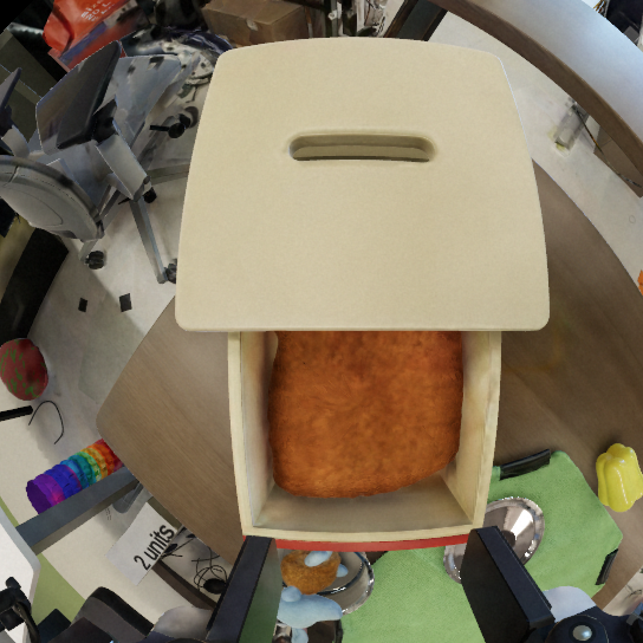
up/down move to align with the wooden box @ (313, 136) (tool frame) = 5.6 inches up
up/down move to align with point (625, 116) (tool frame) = 7.1 inches up
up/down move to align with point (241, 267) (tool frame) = 3.4 inches up
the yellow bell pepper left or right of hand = Right
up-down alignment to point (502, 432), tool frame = 0.8 inches down
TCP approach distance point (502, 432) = 5.7 inches
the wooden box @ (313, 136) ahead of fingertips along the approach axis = 1.8 inches
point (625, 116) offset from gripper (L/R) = 5.5 inches right
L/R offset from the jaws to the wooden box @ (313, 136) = 0.8 inches left
